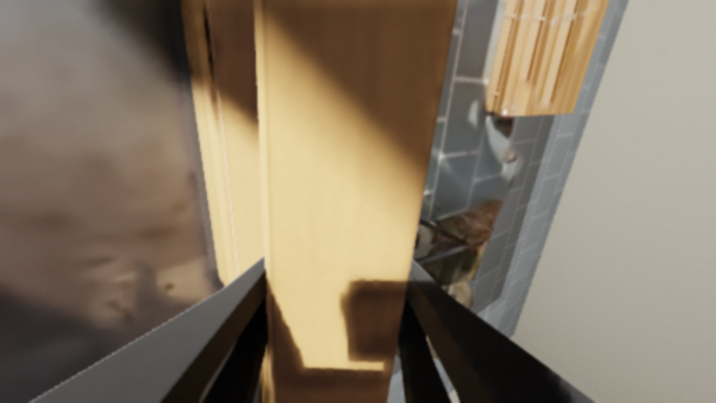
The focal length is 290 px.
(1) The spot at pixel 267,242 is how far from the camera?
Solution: The camera is 88 mm from the spot at pixel 267,242.
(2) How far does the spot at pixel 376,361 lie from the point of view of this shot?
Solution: 106 mm, roughly.
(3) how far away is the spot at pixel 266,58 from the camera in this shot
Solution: It's roughly 68 mm from the lens.
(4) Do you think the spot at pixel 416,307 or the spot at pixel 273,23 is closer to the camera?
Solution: I'd say the spot at pixel 273,23.
